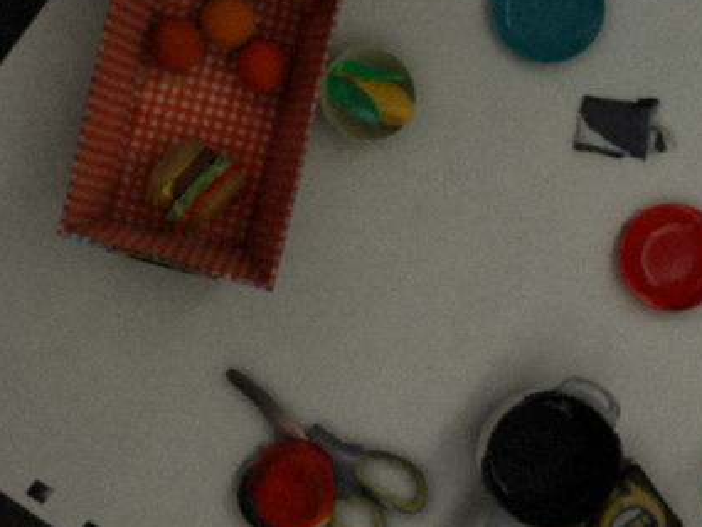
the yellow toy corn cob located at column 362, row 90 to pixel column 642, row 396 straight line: 0.37 meters.
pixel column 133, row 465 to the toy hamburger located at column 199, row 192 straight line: 0.25 meters.
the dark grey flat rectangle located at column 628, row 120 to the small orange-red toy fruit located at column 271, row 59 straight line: 0.32 meters.
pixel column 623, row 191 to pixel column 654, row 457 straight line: 0.24 meters.
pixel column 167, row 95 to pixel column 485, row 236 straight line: 0.30 meters.
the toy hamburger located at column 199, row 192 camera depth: 1.35 meters.
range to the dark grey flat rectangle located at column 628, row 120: 1.44 meters.
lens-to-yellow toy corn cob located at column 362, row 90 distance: 1.38 meters.
